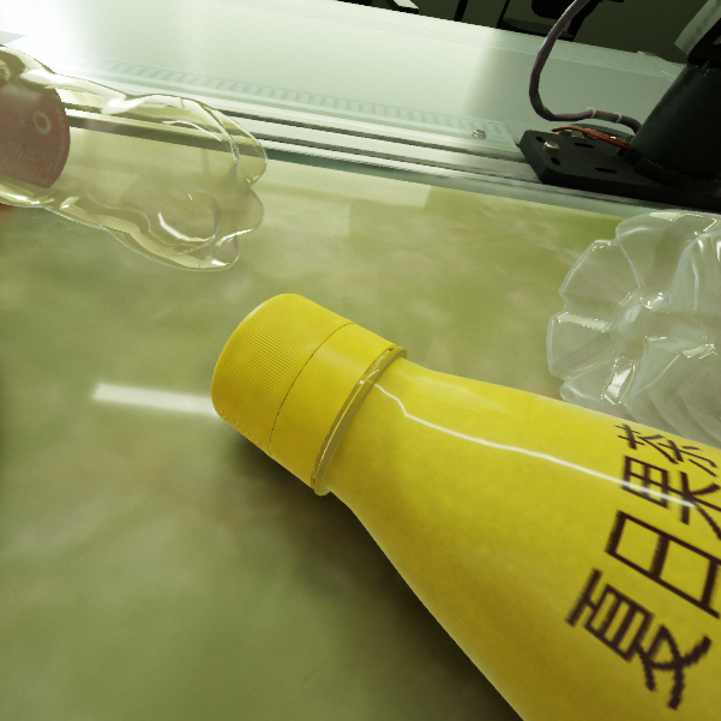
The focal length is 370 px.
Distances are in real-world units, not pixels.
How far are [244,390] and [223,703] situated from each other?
6.2 centimetres

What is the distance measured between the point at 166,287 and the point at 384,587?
0.124m

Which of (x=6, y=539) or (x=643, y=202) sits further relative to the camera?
(x=643, y=202)

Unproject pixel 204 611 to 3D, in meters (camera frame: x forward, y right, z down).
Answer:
(0.087, -0.036, 0.055)

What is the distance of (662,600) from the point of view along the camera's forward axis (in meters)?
0.056

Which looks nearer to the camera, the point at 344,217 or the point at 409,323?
the point at 409,323

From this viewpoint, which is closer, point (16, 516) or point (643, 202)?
point (16, 516)

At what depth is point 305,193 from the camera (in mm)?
197

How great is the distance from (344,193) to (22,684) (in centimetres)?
21.4

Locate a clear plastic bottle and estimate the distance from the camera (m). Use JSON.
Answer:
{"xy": [191, 210], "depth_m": 0.108}

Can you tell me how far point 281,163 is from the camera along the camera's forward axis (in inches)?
8.35

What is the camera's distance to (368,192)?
0.689 feet

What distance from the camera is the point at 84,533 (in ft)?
0.293

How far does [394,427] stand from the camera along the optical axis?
7.6 centimetres

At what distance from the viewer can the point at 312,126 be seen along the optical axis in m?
0.255

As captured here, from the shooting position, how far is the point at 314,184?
20.5cm

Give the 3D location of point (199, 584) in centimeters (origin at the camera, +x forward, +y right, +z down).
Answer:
(9.0, -3.8, 5.1)

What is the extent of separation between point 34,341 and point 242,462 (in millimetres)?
83
